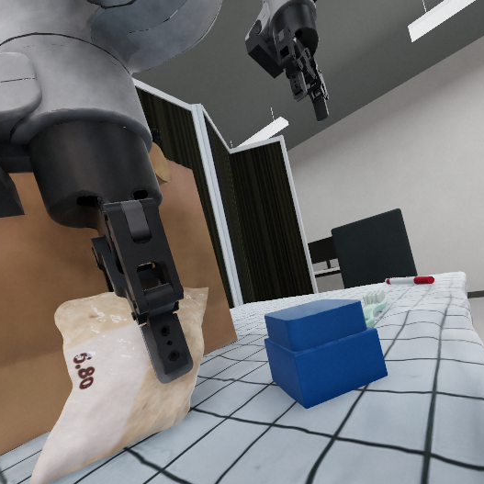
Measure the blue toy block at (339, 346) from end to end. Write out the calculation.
Real size ≈ 8.4 cm
Endpoints: (269, 365), (378, 337)
Apparent size = √((378 - 269)² + (365 - 337)²) = 113 px
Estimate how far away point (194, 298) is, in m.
0.22
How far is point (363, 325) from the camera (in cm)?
17.1
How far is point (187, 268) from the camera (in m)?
0.36
